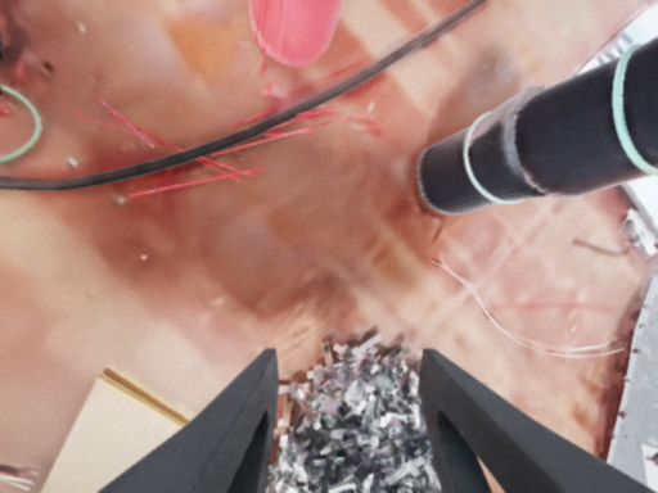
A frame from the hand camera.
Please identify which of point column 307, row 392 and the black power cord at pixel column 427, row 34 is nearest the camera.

point column 307, row 392

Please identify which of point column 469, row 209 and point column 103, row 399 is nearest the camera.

point column 103, row 399

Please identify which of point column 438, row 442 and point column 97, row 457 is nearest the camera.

point column 438, row 442

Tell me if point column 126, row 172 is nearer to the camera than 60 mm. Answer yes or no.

No.

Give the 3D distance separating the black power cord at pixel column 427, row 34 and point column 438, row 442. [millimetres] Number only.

191

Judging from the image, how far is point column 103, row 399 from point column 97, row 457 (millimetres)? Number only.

23

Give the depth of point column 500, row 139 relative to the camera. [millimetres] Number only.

105

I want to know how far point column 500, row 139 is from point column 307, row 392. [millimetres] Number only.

134

